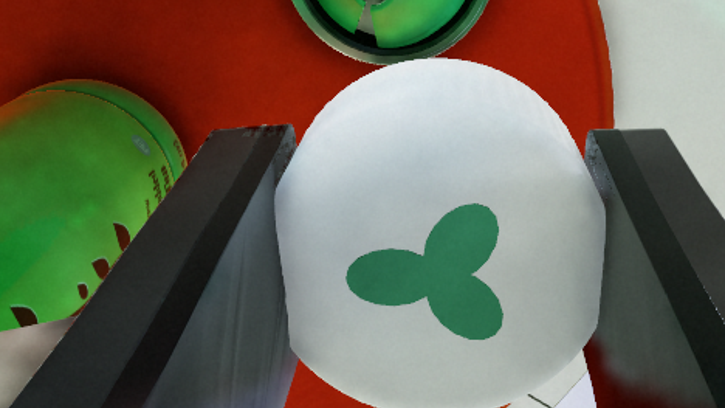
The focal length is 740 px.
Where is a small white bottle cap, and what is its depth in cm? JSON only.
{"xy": [414, 273], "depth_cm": 6.2}
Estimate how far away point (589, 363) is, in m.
0.069
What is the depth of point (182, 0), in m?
0.254
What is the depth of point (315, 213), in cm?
6.0
